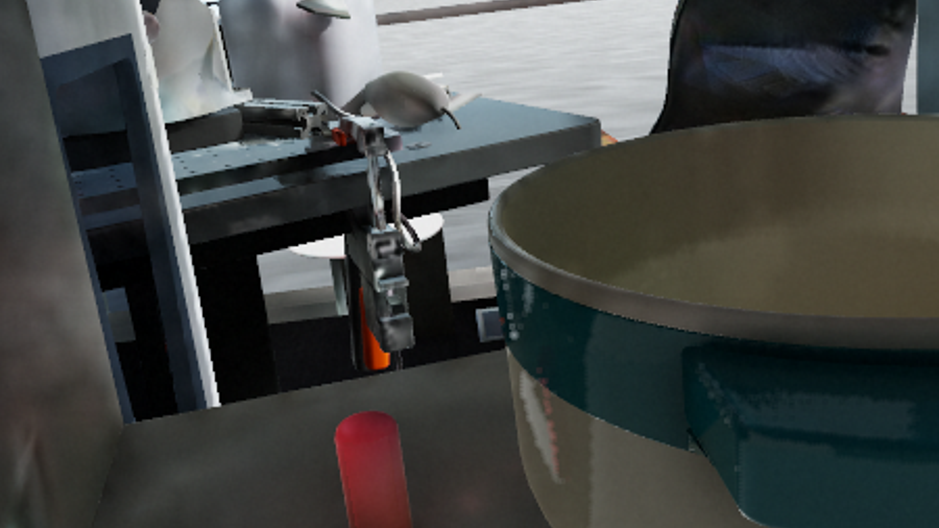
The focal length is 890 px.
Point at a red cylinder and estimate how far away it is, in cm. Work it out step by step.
Location: (380, 485)
Endpoints: (343, 490), (406, 480)
Span in pixels = √((406 - 343)² + (490 - 480)²) = 64 px
True span ≈ 1.2 cm
Depth = focal length × true span / span in pixels = 890 × 1.2 / 64 = 16.7 cm
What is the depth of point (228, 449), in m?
0.216
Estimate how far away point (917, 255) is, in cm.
20.8
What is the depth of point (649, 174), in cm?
21.4
